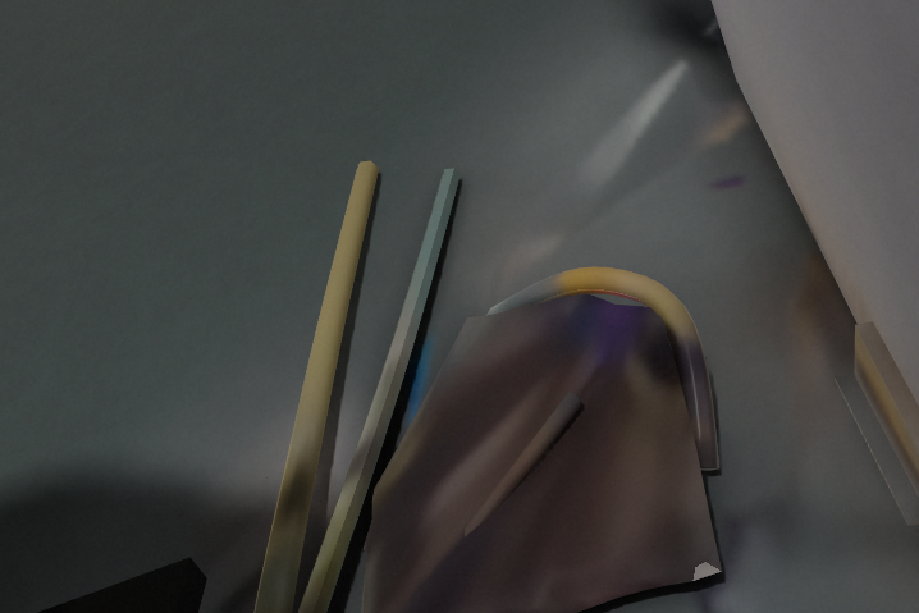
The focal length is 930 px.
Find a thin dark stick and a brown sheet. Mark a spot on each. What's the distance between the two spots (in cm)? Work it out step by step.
Thin dark stick: pixel (565, 413), depth: about 29.9 cm
Brown sheet: pixel (630, 421), depth: about 29.3 cm
Difference in the image plane: about 1.9 cm
Depth difference = 29.9 - 29.3 = 0.6 cm
Total distance = sqrt(difference in the image plane^2 + depth difference^2) = sqrt(1.9^2 + 0.6^2) = 2.0 cm
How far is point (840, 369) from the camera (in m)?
0.31
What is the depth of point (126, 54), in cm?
78.7
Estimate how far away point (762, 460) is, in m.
0.29
